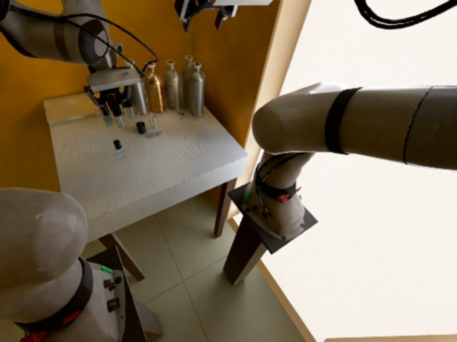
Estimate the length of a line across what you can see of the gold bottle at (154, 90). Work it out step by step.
Physical span: about 17.8 cm
Endpoints: (151, 68), (158, 113)
Apparent span = sqrt((158 - 151)^2 + (113 - 68)^2) = 46 px
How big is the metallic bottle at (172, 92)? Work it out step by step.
Physical span: about 18.7 cm
Endpoints: (171, 65), (173, 110)
Apparent span = sqrt((173 - 171)^2 + (110 - 65)^2) = 45 px
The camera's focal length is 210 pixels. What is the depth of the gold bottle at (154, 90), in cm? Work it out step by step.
Depth = focal length * physical span / apparent span = 210 * 17.8 / 46 = 81.3 cm
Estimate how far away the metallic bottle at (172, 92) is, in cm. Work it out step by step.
Depth = focal length * physical span / apparent span = 210 * 18.7 / 45 = 87.3 cm
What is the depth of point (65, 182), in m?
0.655
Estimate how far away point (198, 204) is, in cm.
158.9
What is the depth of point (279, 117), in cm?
35.6
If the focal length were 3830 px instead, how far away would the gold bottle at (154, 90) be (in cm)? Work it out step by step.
Depth = focal length * physical span / apparent span = 3830 * 17.8 / 46 = 1482.0 cm
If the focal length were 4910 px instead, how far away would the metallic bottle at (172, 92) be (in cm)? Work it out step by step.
Depth = focal length * physical span / apparent span = 4910 * 18.7 / 45 = 2040.4 cm
